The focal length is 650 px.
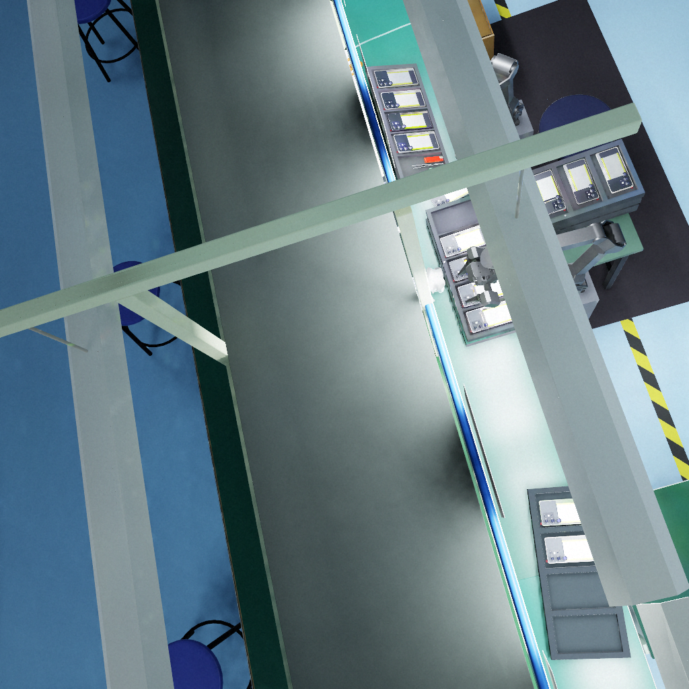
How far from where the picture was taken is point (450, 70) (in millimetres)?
1529

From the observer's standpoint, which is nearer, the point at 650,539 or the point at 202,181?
the point at 650,539

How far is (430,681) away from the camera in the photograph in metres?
1.45

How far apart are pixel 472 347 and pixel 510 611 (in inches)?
39.05

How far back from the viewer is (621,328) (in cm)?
281.2

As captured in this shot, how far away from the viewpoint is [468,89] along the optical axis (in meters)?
1.51

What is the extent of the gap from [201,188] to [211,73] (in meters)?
0.39

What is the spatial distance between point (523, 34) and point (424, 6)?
6.451 ft

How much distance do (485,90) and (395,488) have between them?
0.96 m

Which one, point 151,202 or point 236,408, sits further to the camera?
point 151,202

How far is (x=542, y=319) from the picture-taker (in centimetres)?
133.7

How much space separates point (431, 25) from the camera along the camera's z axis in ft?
5.16

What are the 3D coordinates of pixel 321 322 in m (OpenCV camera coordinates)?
(-0.062, -0.058, 1.716)

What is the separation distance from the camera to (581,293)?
7.111 feet

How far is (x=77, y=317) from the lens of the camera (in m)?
1.57

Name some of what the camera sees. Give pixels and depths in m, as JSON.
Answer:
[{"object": "phone", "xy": [609, 159], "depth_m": 2.310}, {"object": "dark grey tray", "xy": [576, 593], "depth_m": 1.968}]

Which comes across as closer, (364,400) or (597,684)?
(364,400)

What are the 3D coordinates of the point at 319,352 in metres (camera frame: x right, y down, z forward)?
(-0.064, 0.022, 1.695)
